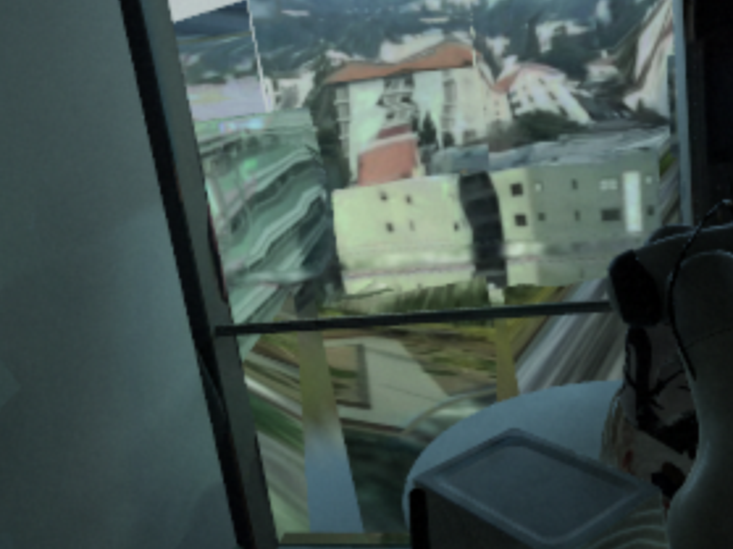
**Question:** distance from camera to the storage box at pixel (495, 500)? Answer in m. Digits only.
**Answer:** 1.27

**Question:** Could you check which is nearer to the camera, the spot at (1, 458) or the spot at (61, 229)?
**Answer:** spot at (1, 458)

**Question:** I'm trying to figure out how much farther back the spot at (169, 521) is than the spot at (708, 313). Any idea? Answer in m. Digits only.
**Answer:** 1.27

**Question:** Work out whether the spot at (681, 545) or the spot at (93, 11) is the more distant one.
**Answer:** spot at (93, 11)

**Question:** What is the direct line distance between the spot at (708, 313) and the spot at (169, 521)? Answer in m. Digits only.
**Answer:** 1.68

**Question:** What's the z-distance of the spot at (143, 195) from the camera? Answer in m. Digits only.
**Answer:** 2.06

